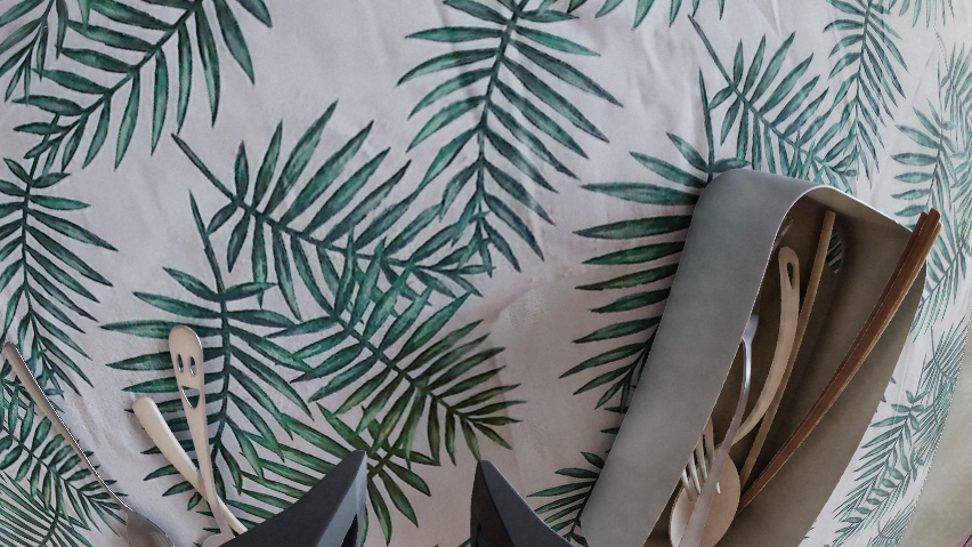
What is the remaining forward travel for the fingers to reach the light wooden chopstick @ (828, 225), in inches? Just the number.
5
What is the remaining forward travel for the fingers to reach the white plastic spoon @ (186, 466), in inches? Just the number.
3
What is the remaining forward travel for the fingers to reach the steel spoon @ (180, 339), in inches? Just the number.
3
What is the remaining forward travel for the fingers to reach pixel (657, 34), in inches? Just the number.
5
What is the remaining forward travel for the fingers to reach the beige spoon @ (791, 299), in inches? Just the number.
4
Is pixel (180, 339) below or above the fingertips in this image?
above
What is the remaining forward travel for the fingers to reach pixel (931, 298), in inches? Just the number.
6
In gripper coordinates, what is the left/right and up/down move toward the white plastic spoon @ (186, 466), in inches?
left 5, down 3
